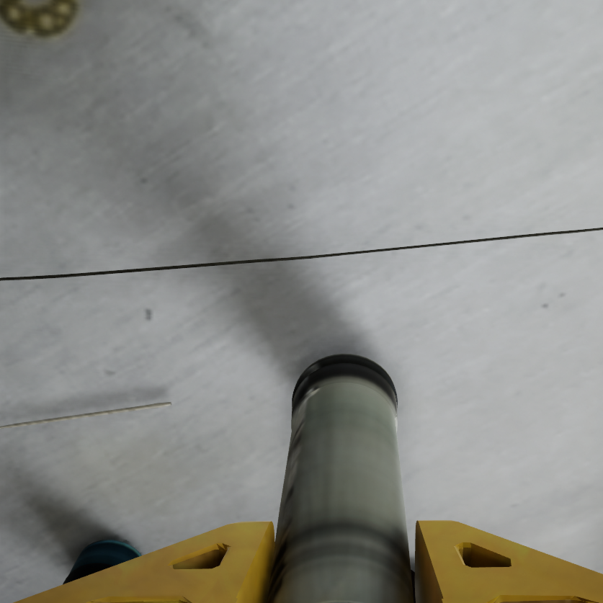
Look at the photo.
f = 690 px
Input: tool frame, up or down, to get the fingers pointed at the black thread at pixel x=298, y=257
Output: Up
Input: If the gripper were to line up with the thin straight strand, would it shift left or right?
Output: Left
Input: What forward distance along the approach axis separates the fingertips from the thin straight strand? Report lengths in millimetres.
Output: 44 millimetres
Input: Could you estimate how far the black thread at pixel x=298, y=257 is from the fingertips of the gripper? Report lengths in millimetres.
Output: 39 millimetres
